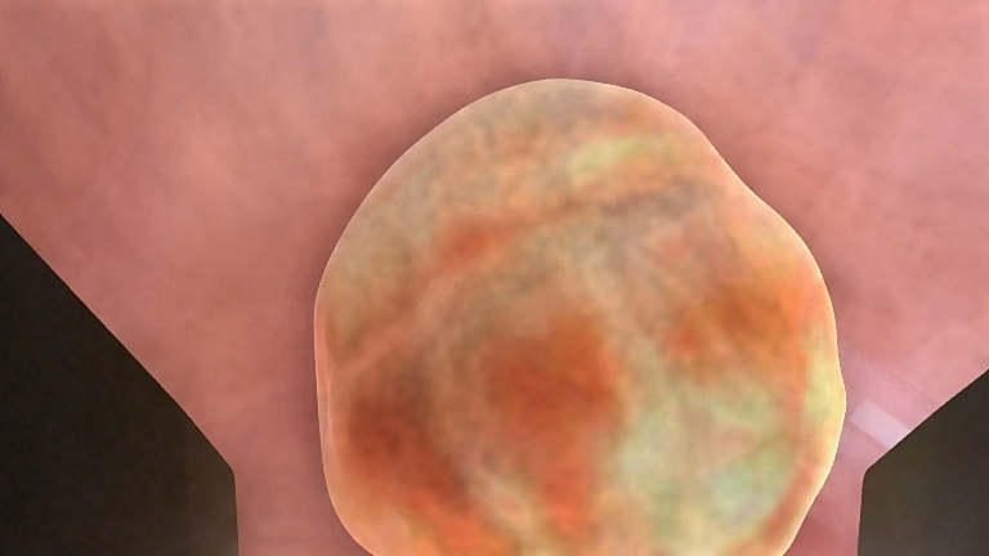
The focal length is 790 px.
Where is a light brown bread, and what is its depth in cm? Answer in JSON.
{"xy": [469, 297], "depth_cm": 9.4}
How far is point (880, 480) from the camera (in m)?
0.089
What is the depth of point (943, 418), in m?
0.077
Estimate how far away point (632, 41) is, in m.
0.125
